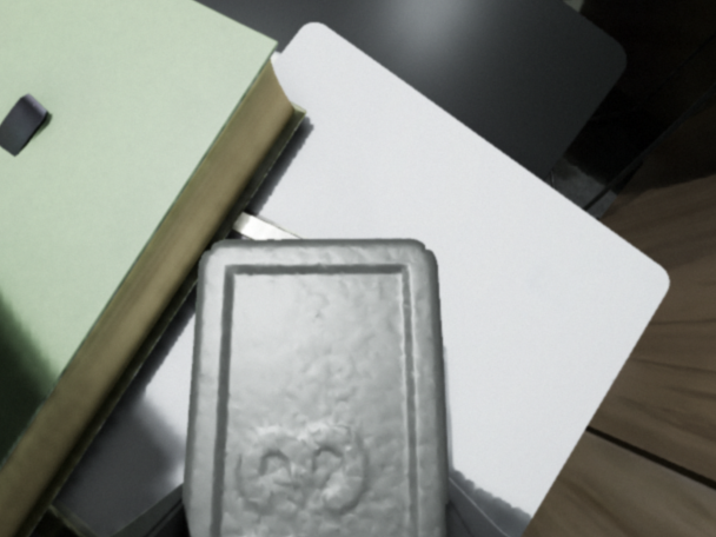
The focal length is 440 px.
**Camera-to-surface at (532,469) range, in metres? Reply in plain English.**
About 0.186 meters from the camera.

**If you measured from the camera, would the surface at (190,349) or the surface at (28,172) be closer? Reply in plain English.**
The surface at (28,172), I think.

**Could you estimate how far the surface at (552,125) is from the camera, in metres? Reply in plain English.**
Looks like 0.260 meters.

